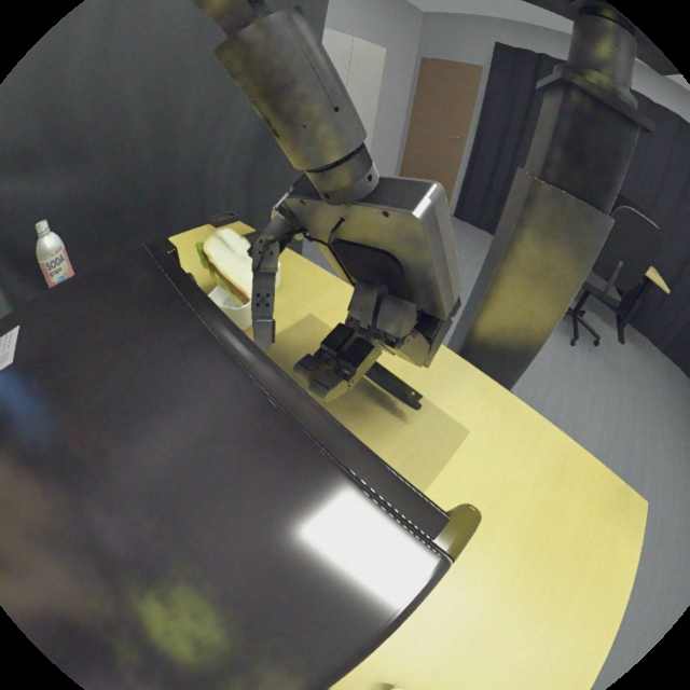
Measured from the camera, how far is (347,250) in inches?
9.10

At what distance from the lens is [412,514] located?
98 mm

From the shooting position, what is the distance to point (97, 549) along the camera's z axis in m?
0.07

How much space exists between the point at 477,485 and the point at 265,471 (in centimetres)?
30.7

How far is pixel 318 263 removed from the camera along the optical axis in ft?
6.85

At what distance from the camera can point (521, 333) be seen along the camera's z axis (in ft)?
1.44

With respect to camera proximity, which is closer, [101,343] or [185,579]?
[185,579]

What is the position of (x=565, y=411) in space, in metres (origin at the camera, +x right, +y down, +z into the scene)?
(1.265, 0.380, 1.355)

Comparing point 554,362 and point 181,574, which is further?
point 554,362

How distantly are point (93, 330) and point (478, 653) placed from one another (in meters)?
0.44

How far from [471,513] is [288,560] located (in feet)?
0.24

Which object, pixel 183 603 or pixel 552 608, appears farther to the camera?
pixel 552 608

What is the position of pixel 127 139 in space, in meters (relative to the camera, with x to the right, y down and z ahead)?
(-0.733, -0.693, 0.643)

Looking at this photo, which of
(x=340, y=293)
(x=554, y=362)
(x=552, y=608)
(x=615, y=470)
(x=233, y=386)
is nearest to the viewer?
(x=233, y=386)

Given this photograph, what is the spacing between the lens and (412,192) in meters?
0.16

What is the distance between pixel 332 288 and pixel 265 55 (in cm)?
47.7

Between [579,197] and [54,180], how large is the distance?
134.8 cm

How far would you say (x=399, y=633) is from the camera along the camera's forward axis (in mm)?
187

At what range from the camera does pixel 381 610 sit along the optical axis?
0.07 meters

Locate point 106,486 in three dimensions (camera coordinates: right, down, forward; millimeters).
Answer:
(-100, 59, 86)

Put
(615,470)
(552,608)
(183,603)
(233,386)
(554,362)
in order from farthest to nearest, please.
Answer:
(554,362) > (615,470) > (552,608) > (233,386) > (183,603)

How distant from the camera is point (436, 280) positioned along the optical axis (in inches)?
7.77

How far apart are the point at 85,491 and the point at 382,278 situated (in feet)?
0.80
